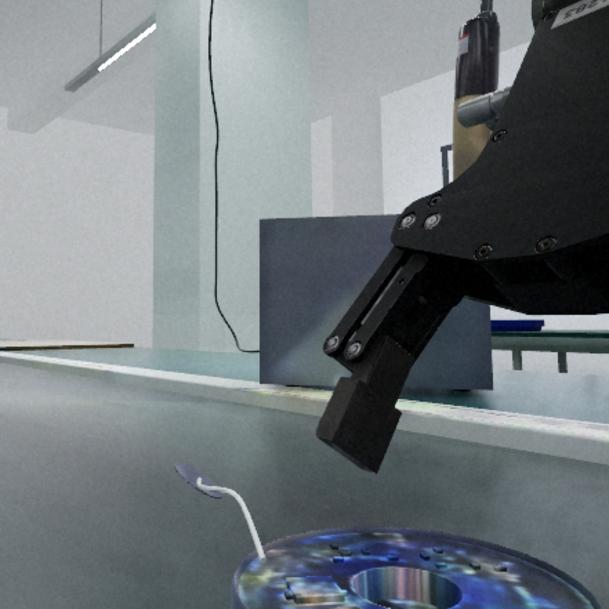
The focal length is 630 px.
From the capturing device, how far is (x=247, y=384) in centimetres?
58.8

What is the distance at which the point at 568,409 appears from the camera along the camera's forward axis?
1.506ft

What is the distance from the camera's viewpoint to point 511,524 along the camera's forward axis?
0.773 feet

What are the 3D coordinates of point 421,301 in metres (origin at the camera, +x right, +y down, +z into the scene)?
(0.031, -0.002, 0.187)

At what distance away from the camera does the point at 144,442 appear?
0.366 metres

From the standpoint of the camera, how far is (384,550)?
0.146 metres

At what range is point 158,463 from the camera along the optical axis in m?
0.314

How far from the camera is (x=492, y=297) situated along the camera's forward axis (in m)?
0.183

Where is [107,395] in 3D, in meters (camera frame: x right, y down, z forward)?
(-0.194, 0.086, 0.596)

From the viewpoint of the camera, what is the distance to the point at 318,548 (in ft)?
0.475

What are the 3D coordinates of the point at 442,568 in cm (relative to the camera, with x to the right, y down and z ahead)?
(2.6, 5.2, 13.7)

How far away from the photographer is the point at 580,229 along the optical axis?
14.4 cm
